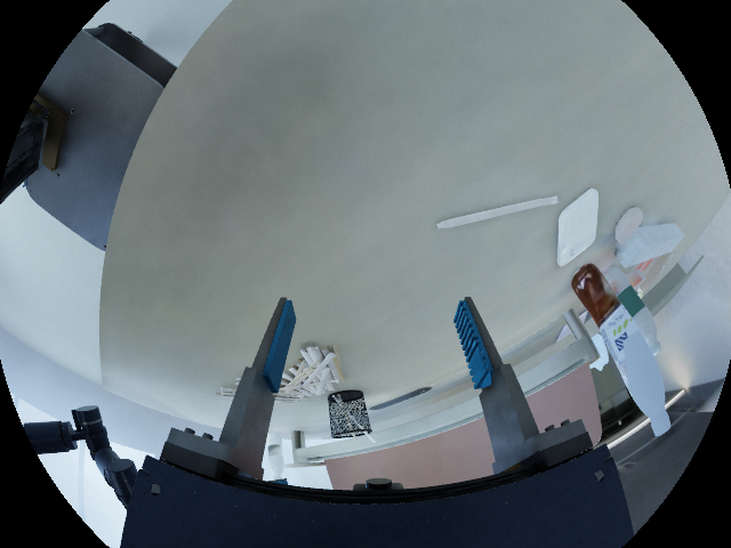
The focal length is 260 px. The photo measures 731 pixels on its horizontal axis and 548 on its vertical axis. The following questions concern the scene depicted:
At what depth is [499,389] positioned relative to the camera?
89 mm

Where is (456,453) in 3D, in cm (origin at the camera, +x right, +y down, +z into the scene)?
(22.3, 44.2, 50.1)

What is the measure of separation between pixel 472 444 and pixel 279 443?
0.738 m

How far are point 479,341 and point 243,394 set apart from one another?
0.338 ft

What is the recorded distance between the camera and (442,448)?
53.1 cm

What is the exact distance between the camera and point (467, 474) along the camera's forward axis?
0.454m

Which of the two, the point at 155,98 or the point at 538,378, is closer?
the point at 155,98

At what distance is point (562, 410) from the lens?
0.395 metres

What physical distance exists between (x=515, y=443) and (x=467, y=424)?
583 mm

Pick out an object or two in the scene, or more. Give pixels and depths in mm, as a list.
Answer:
- pale blue-grey slab (632, 254): 277 mm
- pale round disc (628, 224): 252 mm
- drink bottle (587, 276): 318 mm
- black mesh cup (351, 391): 519 mm
- white rounded slab (569, 247): 272 mm
- stray white stick (535, 204): 219 mm

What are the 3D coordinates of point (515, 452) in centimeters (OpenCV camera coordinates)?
(5.5, 6.5, 6.7)

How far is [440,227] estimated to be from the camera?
0.223 meters

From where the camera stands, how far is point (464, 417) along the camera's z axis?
0.526 m

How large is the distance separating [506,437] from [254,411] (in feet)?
0.323

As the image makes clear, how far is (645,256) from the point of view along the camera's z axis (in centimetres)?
28.0

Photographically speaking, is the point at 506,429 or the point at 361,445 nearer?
the point at 506,429

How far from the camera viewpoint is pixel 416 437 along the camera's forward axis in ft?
1.894

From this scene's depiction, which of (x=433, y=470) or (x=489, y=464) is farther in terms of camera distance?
(x=433, y=470)
